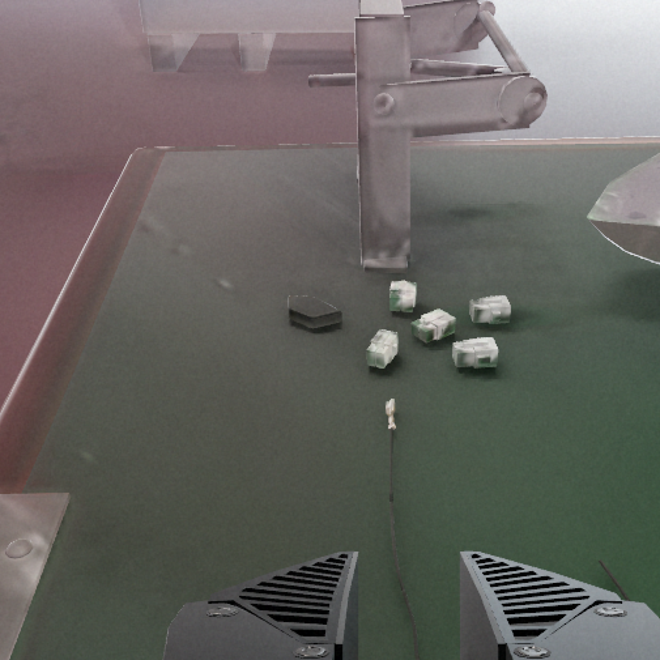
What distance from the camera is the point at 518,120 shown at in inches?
16.71

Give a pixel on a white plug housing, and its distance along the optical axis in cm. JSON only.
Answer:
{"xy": [465, 356], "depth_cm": 37.1}

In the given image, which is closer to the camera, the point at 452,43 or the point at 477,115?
the point at 477,115

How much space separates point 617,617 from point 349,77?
36.6 cm

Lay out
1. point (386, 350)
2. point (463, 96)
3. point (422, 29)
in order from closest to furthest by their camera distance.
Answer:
point (386, 350) → point (463, 96) → point (422, 29)

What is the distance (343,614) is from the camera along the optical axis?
141mm

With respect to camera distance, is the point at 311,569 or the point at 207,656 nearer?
the point at 207,656

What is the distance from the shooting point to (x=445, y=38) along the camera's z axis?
526 mm

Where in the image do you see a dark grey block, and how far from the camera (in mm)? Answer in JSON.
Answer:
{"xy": [309, 309], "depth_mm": 412}

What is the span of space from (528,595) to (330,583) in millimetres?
38

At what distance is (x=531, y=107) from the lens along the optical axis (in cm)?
41.9

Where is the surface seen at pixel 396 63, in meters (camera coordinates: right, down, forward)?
(0.034, -0.135, 0.418)

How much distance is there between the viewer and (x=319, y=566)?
0.590ft

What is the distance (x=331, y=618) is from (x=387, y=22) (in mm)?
338

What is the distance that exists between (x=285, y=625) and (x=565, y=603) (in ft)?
0.16

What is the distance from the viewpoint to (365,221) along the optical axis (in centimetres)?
45.2

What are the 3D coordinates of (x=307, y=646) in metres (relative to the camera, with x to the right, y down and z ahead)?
(-0.003, 0.048, 0.125)

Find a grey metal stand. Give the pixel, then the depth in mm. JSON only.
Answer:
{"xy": [377, 49], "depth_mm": 414}

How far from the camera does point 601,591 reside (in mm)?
153

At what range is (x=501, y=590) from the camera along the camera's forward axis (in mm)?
155
